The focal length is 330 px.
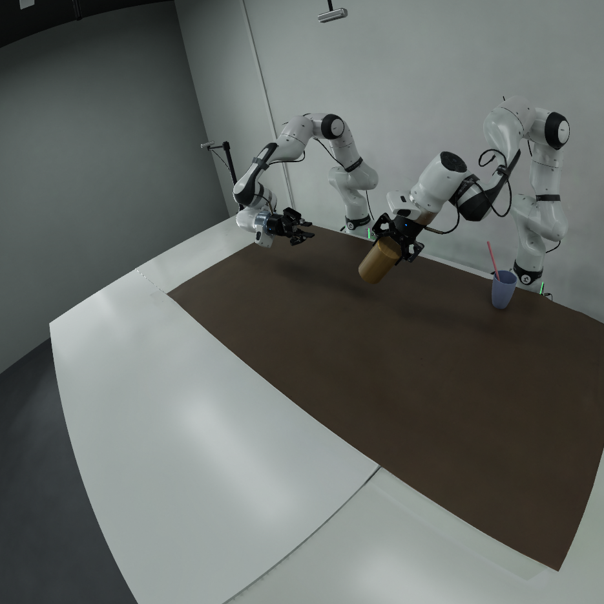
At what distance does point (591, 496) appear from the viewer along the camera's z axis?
0.41m

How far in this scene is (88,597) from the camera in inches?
32.97

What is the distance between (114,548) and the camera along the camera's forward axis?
506 millimetres

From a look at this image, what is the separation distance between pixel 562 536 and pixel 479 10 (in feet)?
6.03

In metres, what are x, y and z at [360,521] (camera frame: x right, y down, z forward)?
(0.115, 0.431, 0.536)

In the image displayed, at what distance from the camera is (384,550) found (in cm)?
47.7

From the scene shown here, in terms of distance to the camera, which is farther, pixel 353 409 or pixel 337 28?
pixel 337 28

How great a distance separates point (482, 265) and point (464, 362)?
110.9cm

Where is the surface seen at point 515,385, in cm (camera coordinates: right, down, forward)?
(54.6, 21.2, 69.5)

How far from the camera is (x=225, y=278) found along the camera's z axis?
1378 millimetres

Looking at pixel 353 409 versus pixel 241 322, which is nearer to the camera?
pixel 353 409

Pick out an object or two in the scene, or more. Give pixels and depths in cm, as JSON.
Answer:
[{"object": "blue cup", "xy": [499, 297], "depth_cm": 88.4}]

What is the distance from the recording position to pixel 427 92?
1335mm

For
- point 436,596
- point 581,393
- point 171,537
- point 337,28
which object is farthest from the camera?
point 337,28

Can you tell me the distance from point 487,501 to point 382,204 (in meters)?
1.81

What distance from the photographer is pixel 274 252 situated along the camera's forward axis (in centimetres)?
148.9

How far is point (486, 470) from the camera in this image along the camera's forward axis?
552mm

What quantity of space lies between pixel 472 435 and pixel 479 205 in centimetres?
53.0
